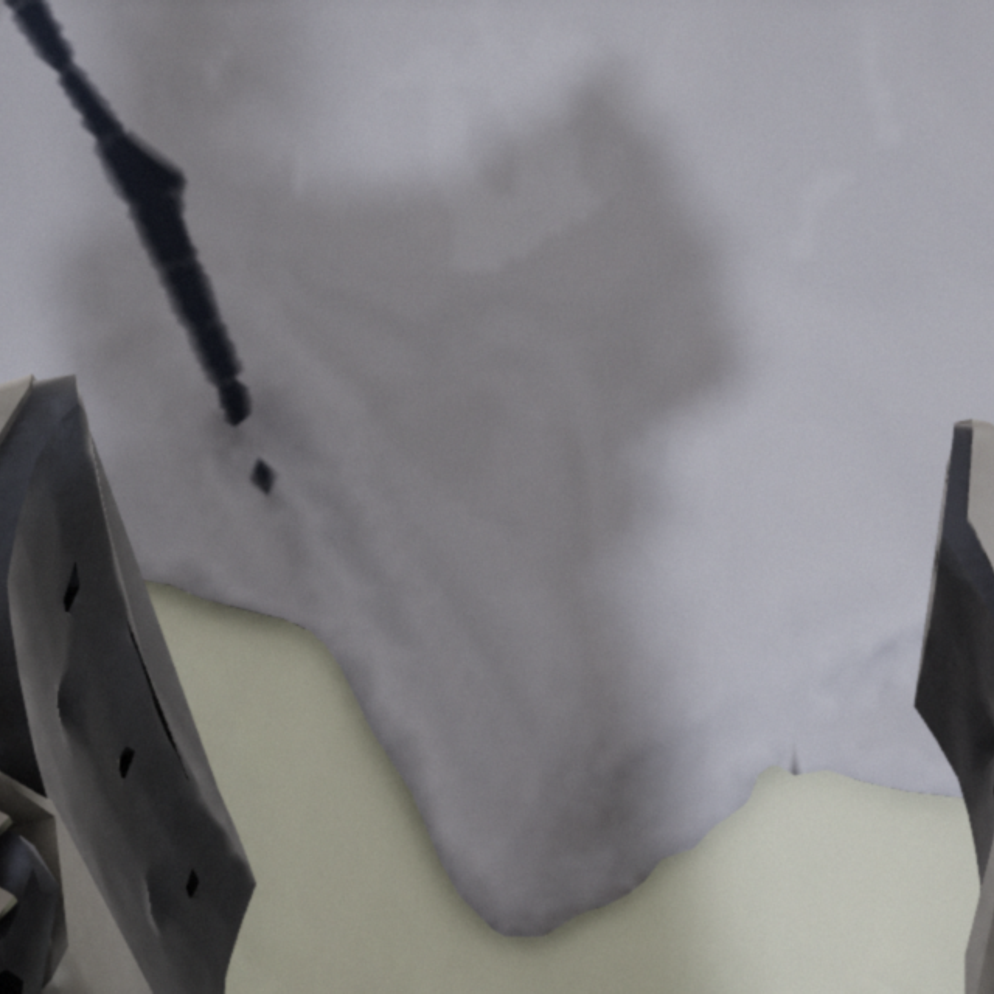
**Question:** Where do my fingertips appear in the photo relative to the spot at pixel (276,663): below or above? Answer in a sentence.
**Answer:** The fingertips appear above the spot at pixel (276,663) in the photo.

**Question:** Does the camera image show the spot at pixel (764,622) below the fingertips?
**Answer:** Yes.

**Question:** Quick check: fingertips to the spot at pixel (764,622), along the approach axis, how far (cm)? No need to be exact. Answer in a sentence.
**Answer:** The along-axis distance from the fingertips to the spot at pixel (764,622) works out to 7 centimeters.

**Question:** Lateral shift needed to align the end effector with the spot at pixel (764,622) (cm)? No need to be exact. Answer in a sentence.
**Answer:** With respect to the gripper tips, the lateral displacement of the spot at pixel (764,622) is 3 centimeters right.

